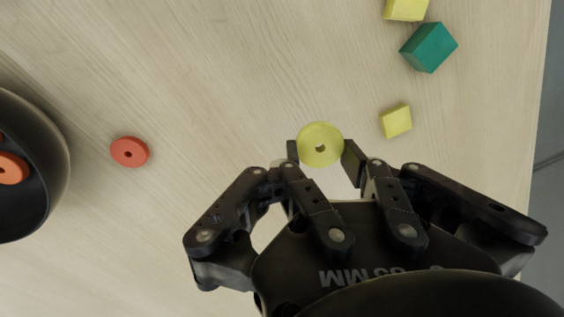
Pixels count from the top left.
Q: Is the red-orange ring at column 136, row 156 positioned to the left or right of the gripper in this frame?
A: left
Q: How far do I need to slide sideways to line up with the green block at column 417, row 52 (centimetres)?
A: right 10.2
Q: Looking at this photo, what's the depth of the red-orange ring at column 136, row 156 (centimetres)? Just the number.
A: 24.1
Q: How far ahead, along the approach direction, is the green block at column 417, row 52 from the gripper fingers (centimetres)? Just the number.
A: 6.9
